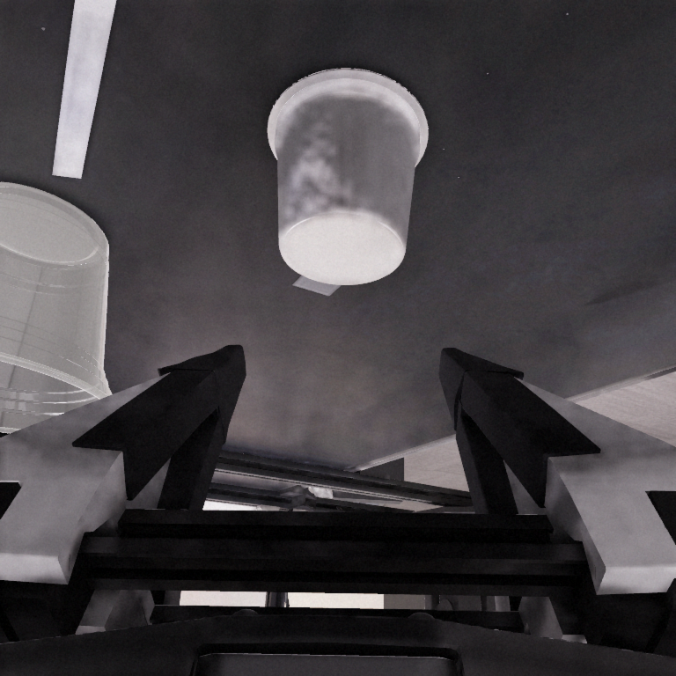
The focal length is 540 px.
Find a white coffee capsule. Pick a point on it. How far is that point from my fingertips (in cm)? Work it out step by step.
Where the fingertips would meet: pixel (341, 372), depth ~ 16.8 cm
White coffee capsule: pixel (332, 225), depth ~ 14.1 cm
Forward = object depth - fingertip depth = 14.1 - 16.8 = -2.7 cm
Right of the fingertips ~ -0.3 cm
Down from the fingertips ~ -4.0 cm
Distance = sqrt(forward**2 + right**2 + down**2) = sqrt((-2.7)**2 + (-0.3)**2 + (-4.0)**2) = 4.8 cm
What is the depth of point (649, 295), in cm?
24.6
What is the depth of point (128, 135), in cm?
17.4
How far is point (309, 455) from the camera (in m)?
0.546
